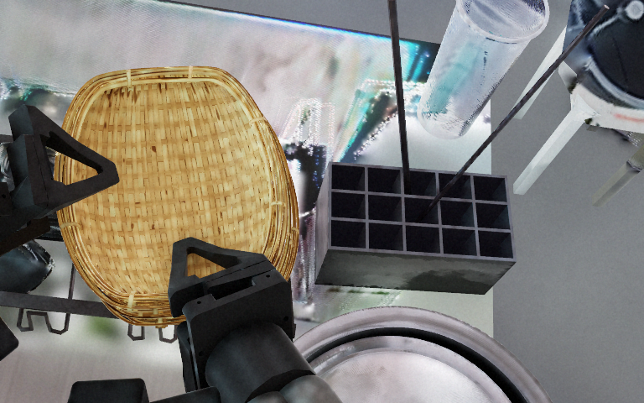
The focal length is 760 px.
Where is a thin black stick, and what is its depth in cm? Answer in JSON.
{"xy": [465, 167], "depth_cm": 69.5}
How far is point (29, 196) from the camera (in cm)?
43.0
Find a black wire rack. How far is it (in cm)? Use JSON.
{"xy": [22, 303], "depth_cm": 68.6}
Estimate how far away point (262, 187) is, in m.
0.557
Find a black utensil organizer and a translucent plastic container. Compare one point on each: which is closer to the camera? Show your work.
Black utensil organizer: at (459, 260), depth ~ 71.4 cm
Translucent plastic container: at (449, 96), depth ~ 80.5 cm
Comparison: 71.4 < 80.5
Answer: black utensil organizer
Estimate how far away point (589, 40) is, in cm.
149.6
